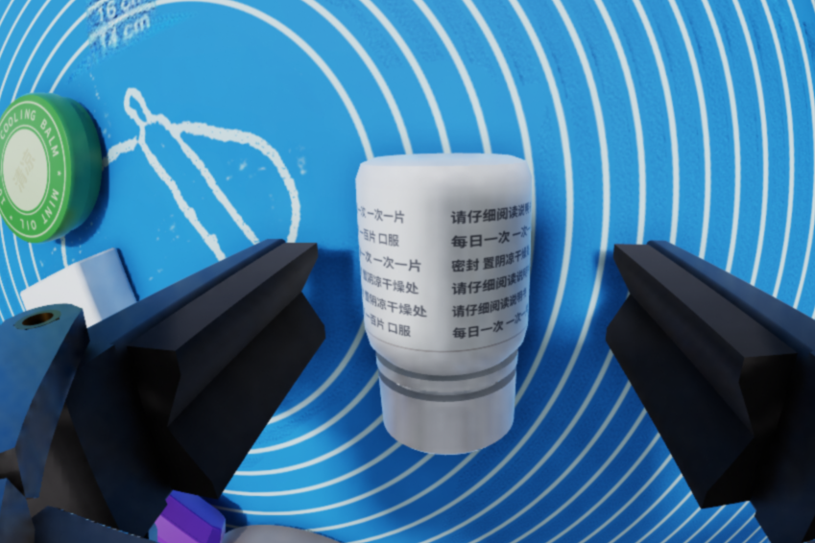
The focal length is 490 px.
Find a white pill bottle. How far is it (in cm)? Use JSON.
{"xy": [446, 326], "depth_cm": 8.9}
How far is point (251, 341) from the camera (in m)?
0.07
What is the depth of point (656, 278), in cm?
7.3
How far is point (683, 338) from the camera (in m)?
0.07
